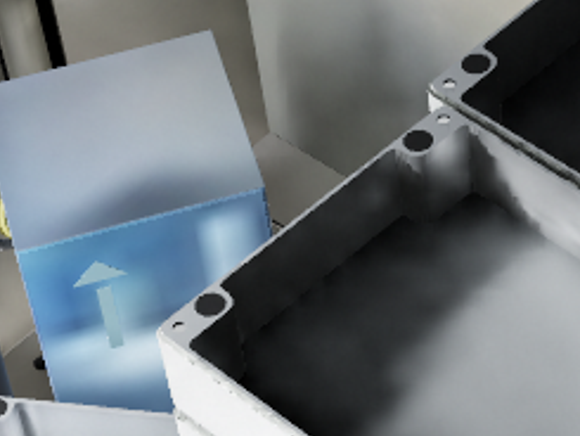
Q: Range to the point at (325, 152)? In metres, please. Leave out the unit.
A: 1.76
Q: What's the straight distance from the point at (325, 152) over to the point at (157, 131)? In metres, please. Leave out the unit.
A: 0.30
Q: Taking depth into account, what's the distance between the point at (285, 268) and the point at (557, 358)? In metres, please. Leave out the unit.
A: 0.11
Q: Distance of the point at (126, 214) from the lens? In metres, please. Leave out the unit.
A: 1.43
Q: depth from camera for the point at (285, 268)
In metres, please. Leave out the unit.
A: 1.16
